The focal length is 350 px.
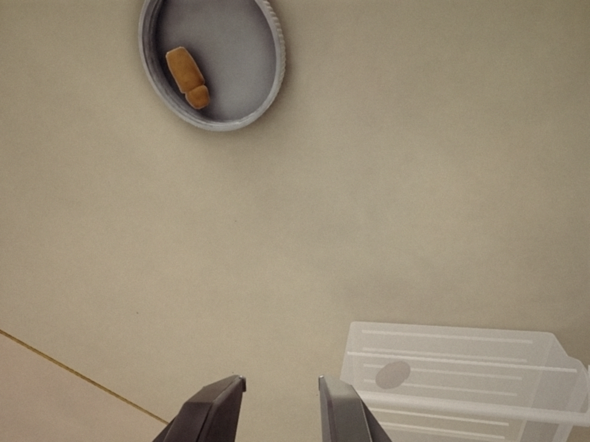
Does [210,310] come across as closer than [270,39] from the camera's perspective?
No

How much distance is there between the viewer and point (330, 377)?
0.326 feet

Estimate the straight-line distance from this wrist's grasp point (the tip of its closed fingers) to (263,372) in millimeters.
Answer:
120

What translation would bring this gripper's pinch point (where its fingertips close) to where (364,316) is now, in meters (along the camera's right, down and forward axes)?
(0.038, 0.002, 0.071)

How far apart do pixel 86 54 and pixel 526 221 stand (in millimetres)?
181

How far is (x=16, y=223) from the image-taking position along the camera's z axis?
19.1 centimetres

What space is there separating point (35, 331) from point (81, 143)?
16.1 cm

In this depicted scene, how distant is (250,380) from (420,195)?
157 mm

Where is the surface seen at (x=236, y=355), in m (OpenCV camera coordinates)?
(-0.035, 0.080, 0.210)

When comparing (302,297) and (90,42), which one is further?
(302,297)

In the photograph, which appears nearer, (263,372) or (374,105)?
(374,105)

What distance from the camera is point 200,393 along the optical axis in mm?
81

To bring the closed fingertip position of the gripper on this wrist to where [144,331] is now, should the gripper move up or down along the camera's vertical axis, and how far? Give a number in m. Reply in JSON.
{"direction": "down", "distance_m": 0.022}

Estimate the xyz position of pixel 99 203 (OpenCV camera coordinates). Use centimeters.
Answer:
(-9.6, -0.9, 17.2)

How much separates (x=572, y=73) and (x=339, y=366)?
166 millimetres

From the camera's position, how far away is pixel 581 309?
149mm

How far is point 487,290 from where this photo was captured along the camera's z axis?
6.05 inches

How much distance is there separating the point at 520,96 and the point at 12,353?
1.129ft

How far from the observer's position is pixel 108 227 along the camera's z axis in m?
0.18

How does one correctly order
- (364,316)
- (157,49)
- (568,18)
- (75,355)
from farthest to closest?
1. (75,355)
2. (364,316)
3. (157,49)
4. (568,18)

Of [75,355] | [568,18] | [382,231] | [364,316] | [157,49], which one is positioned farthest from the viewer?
[75,355]

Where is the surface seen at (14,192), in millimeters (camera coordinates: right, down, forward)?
(-144, -15, 180)

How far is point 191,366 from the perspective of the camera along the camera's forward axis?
225 millimetres

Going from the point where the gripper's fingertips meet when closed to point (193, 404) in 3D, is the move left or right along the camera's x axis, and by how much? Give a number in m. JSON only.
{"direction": "left", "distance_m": 0.018}

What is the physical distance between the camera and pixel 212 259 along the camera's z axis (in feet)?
0.58

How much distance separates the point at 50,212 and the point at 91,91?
0.247ft

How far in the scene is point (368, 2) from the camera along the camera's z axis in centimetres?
11.0
